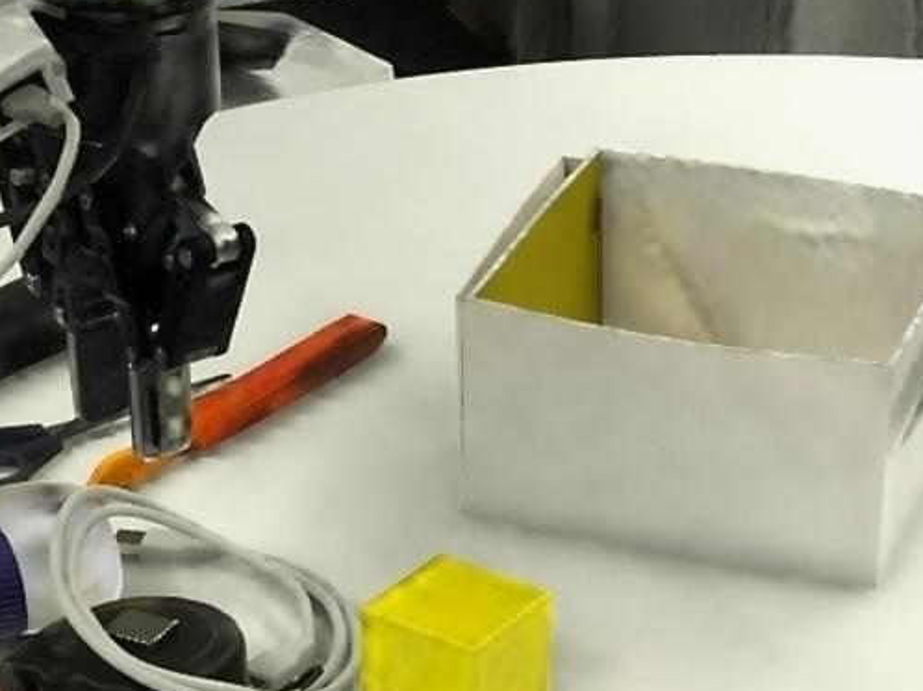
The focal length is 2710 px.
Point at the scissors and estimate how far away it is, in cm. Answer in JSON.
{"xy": [17, 447], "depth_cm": 112.4}
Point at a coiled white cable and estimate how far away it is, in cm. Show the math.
Position in the image: (65, 588)
Edges: (50, 550), (351, 680)
Span in pixels = sqrt((351 - 50)**2 + (680 - 550)**2) = 328 px
Real span ~ 11.6 cm
Depth = focal length * real span / span in pixels = 2710 * 11.6 / 328 = 95.8 cm
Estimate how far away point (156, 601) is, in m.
0.976
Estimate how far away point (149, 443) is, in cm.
99.3
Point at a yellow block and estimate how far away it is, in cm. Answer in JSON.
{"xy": [482, 678], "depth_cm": 94.2}
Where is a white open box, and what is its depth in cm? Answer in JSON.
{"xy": [797, 434], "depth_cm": 105.5}
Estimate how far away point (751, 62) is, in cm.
161.9
